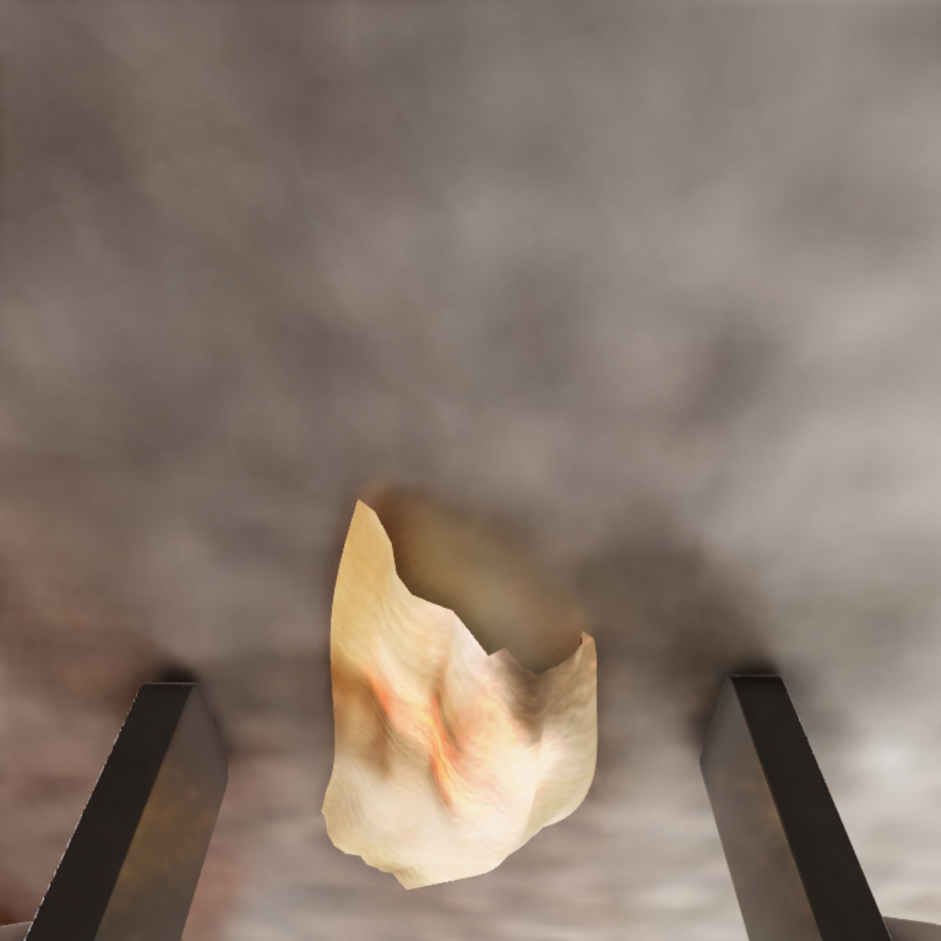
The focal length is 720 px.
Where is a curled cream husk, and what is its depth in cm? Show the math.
Location: (536, 743)
Endpoints: (332, 691), (596, 704)
Span in the image = sqrt((596 - 332)^2 + (704 - 691)^2) = 264 px
Real span: about 3.4 cm
Depth = focal length * real span / span in the image = 720 * 3.4 / 264 = 9.3 cm
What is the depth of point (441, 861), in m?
0.104
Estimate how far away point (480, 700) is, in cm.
7.9
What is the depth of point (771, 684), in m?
0.091
